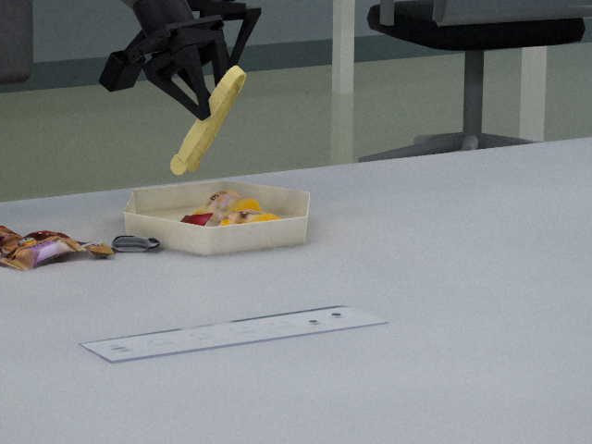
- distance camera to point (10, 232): 2.62 m.
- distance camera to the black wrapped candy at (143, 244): 2.58 m.
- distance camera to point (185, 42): 2.58 m.
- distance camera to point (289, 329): 2.30 m.
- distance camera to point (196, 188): 2.77 m.
